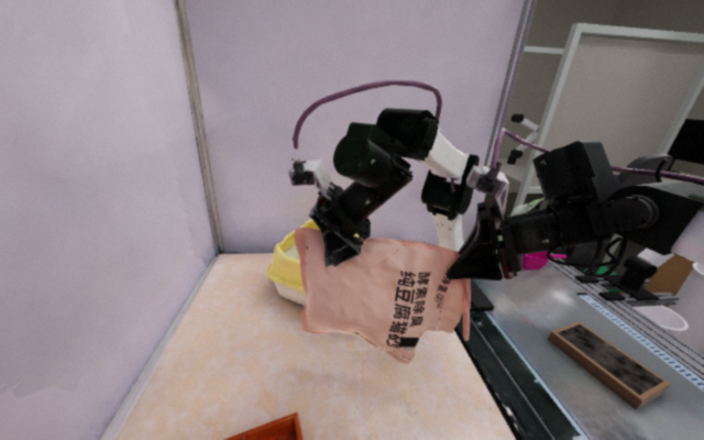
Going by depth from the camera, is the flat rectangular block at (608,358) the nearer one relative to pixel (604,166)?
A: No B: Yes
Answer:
A
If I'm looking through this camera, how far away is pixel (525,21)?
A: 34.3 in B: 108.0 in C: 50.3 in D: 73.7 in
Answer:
A
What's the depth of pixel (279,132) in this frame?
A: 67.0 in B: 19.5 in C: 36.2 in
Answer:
C
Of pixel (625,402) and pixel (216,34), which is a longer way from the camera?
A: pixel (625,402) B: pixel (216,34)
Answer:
B
